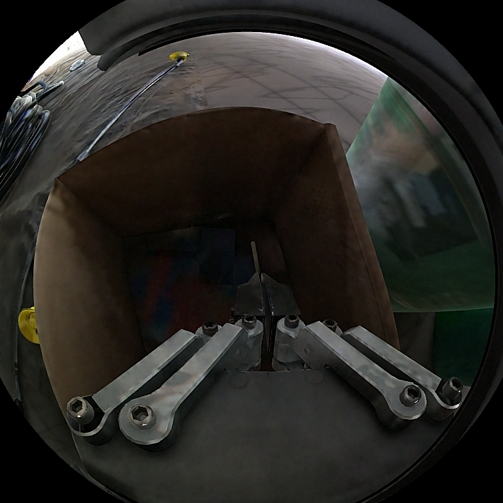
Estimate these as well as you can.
> how much to nudge the hand left or right for the dark blue panel @ (x=214, y=270)
left 45 millimetres
> If the end effector travels 30 millimetres straight along where it's pointed, does it stop short of the dark blue panel @ (x=214, y=270)?
yes
